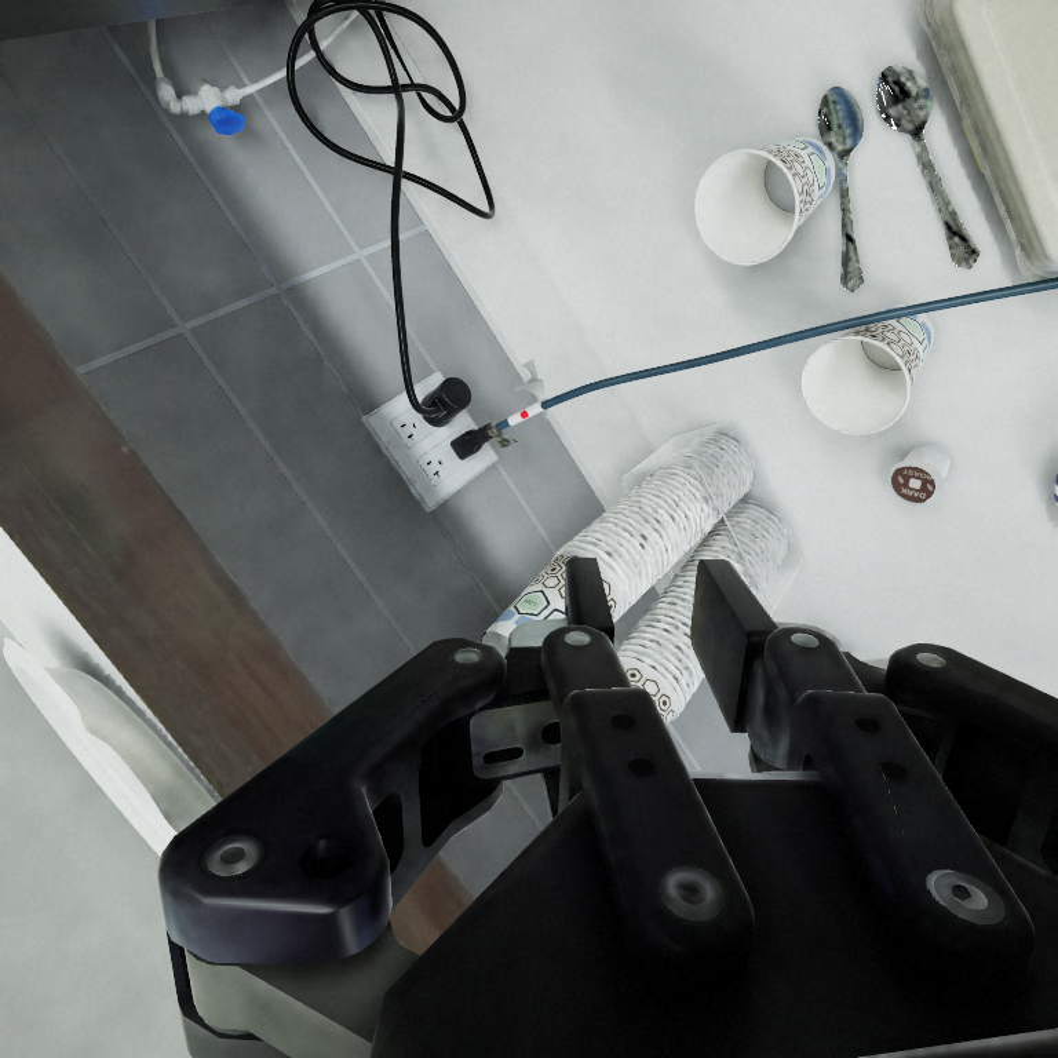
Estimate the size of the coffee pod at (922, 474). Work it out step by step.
True size ≈ 6.2 cm
Opposite edges: (898, 499), (946, 451)
Size in the image = √((946 − 898)² + (499 − 451)²) = 68 px
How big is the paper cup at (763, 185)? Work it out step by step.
True size ≈ 12.0 cm
Opposite edges: (711, 250), (803, 137)
Size in the image = √((803 − 711)² + (250 − 137)²) = 146 px
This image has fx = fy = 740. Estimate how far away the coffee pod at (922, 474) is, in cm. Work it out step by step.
Depth = focal length × true size / size in the image = 740 × 6.2 / 68 = 67.5 cm
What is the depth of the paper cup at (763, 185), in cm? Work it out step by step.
Depth = focal length × true size / size in the image = 740 × 12.0 / 146 = 60.8 cm
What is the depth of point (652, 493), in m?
0.778
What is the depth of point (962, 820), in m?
0.079
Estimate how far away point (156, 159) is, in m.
0.678
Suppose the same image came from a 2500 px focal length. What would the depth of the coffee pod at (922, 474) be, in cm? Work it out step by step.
Depth = focal length × true size / size in the image = 2500 × 6.2 / 68 = 227.9 cm
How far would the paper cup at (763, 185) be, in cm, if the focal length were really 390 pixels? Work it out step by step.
Depth = focal length × true size / size in the image = 390 × 12.0 / 146 = 32.1 cm
